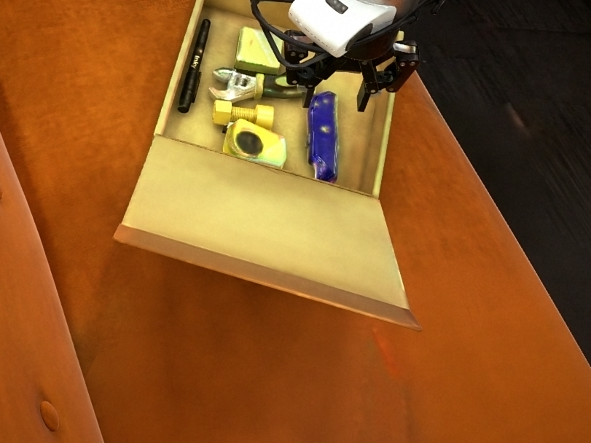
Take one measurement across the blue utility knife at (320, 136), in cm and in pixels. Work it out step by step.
Real span ≈ 3.6 cm
Endpoints: (306, 136), (338, 137)
Apparent span = sqrt((338 - 306)^2 + (137 - 136)^2) = 32 px
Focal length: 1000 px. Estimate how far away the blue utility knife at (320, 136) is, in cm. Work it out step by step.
Depth = focal length * real span / apparent span = 1000 * 3.6 / 32 = 112.5 cm
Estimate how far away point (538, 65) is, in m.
1.921
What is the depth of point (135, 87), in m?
1.138
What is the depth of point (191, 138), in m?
1.112
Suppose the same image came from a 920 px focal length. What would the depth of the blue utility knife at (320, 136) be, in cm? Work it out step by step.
Depth = focal length * real span / apparent span = 920 * 3.6 / 32 = 103.5 cm
